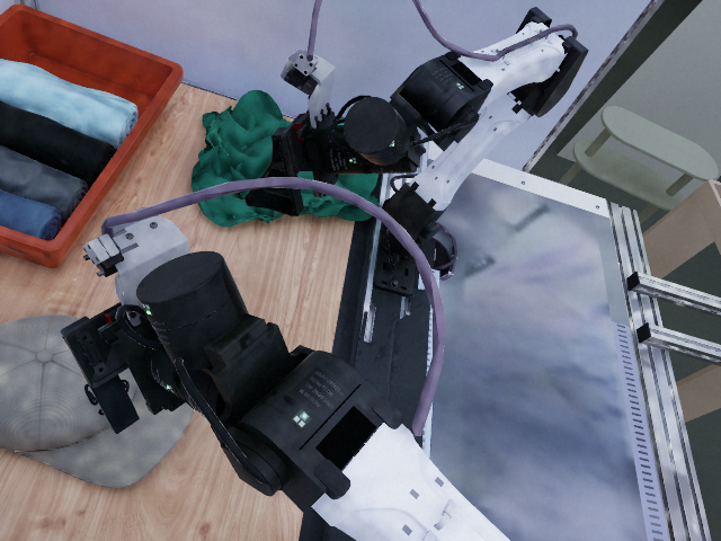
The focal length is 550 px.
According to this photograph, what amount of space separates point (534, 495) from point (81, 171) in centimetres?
83.0

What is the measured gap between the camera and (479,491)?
0.797m

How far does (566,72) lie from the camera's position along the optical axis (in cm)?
72.7

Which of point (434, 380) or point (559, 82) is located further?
point (559, 82)

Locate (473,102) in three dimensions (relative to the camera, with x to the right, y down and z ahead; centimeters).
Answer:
(12.3, -18.3, 60.1)

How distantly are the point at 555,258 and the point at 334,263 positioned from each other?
0.467 meters

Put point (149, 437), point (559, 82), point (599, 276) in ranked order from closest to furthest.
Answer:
point (149, 437), point (559, 82), point (599, 276)

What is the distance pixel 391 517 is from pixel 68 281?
2.191 feet

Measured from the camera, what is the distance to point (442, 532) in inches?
11.72

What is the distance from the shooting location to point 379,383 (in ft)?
2.775

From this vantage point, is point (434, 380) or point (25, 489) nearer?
point (434, 380)

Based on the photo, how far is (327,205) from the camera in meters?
0.977

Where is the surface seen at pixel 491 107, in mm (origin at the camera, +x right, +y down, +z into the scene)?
(190, -236, 803)

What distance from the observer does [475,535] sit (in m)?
0.302

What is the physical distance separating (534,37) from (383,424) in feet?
1.810

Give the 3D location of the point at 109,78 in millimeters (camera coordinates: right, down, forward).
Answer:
(-456, -350, 1009)

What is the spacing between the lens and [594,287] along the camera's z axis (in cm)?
109.8

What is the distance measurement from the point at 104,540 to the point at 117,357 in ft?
1.103

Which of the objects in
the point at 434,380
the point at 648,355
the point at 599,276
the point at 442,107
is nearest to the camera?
the point at 434,380

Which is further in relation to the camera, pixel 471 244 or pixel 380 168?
pixel 471 244

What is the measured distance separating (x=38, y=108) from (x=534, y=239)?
36.09 inches

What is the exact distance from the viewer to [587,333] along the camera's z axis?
1.027 m

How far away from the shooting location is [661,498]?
2.903ft
